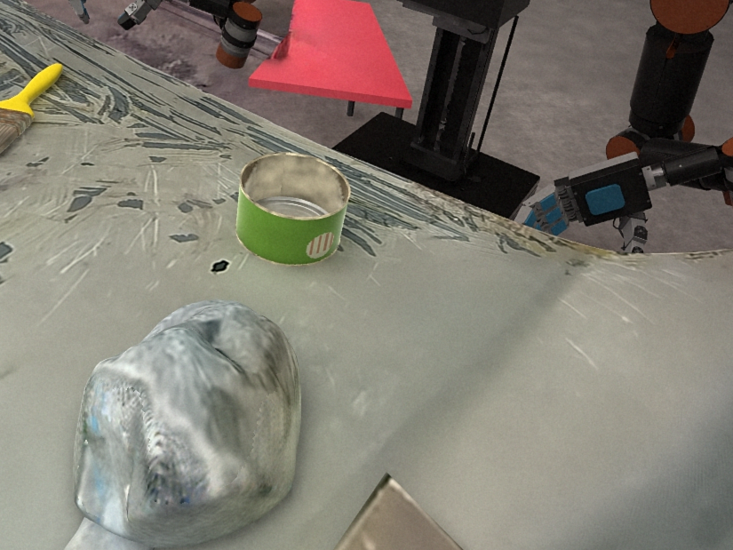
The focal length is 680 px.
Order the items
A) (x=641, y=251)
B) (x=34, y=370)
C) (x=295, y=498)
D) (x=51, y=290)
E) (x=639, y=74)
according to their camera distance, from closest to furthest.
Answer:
(x=295, y=498) → (x=34, y=370) → (x=51, y=290) → (x=641, y=251) → (x=639, y=74)

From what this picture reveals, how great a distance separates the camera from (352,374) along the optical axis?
0.54 metres

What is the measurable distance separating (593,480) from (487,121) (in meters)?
1.39

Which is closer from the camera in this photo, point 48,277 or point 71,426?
point 71,426

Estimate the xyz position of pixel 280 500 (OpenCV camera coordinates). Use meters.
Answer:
(-0.056, 0.146, 0.444)

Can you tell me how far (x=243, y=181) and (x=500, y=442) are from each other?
1.049 ft

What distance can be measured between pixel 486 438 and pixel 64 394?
0.31 m

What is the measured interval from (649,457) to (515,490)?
12.7cm

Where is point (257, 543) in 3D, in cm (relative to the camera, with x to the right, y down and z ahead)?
(-6.8, 16.8, 42.8)

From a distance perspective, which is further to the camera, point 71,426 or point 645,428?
point 645,428

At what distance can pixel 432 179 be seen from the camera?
5.965 ft

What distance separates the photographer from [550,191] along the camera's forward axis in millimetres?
1175

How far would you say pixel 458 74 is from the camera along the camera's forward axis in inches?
67.24

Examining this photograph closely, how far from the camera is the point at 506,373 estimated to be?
1.870 feet

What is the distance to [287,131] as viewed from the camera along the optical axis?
2.579 ft

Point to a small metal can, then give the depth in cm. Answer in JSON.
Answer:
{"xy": [273, 227], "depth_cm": 58.7}

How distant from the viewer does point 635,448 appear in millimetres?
547

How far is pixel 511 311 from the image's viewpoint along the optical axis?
0.63 meters
